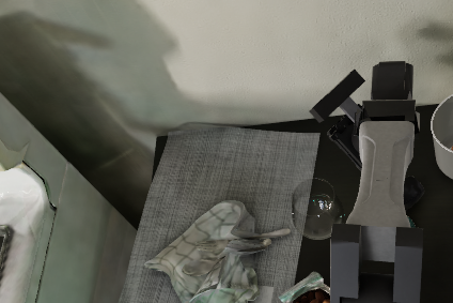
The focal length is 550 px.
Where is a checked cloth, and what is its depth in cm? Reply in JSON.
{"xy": [209, 301], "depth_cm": 99.3}
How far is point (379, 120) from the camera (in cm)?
70.4
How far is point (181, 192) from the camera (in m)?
1.120
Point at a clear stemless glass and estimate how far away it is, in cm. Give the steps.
Position in the image: (316, 222)
Edges: (318, 177), (318, 239)
Span in pixels = 239 − 177 = 62 px
True span ≈ 10.7 cm
Depth = focal length × true span ÷ span in pixels = 550 × 10.7 ÷ 62 = 94.9 cm
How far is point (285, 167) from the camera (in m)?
1.078
